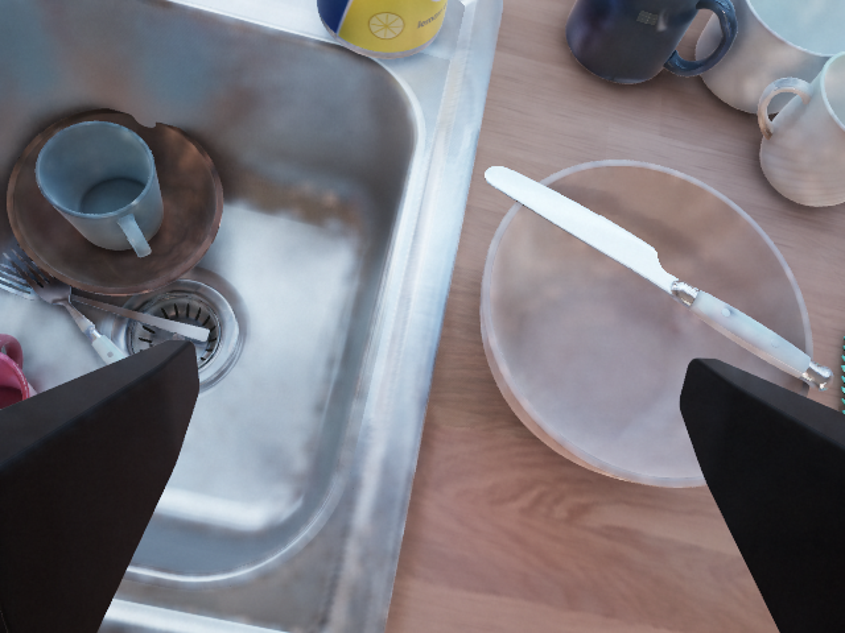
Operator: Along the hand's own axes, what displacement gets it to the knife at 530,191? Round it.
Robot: right: 6 centimetres, then down: 3 centimetres, then forward: 26 centimetres
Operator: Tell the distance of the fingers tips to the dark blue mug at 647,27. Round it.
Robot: 45 centimetres
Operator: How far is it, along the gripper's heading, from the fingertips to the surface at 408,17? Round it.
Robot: 40 centimetres
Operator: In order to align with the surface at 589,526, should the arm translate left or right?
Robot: right
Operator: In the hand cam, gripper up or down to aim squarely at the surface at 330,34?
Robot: up
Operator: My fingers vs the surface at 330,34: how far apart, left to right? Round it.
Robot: left: 7 centimetres
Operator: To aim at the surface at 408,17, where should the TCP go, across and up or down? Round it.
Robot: left: 1 centimetre and up: 6 centimetres
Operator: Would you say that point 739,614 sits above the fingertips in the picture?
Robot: no
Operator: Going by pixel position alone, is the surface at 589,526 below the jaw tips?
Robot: yes
